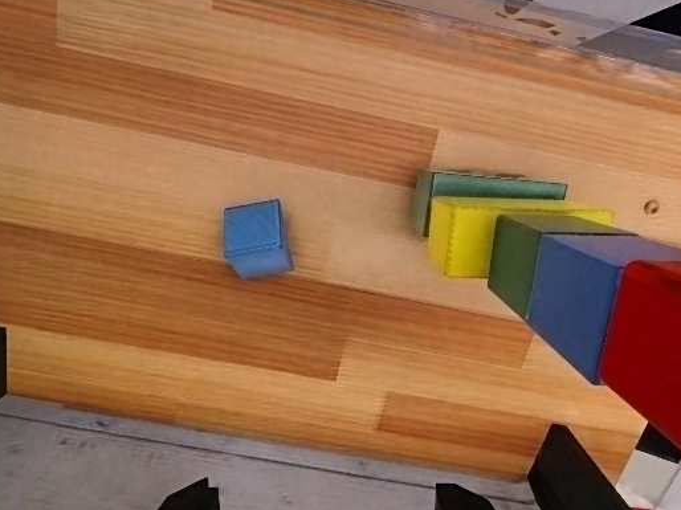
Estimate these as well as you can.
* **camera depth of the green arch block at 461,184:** 6.3 inches
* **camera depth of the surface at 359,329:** 8.3 inches
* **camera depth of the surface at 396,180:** 7.4 inches
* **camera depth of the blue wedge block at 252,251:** 6.9 inches
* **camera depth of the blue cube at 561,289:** 3.8 inches
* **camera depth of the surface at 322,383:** 8.7 inches
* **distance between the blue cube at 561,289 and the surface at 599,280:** 0.5 inches
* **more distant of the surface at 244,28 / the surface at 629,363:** the surface at 244,28
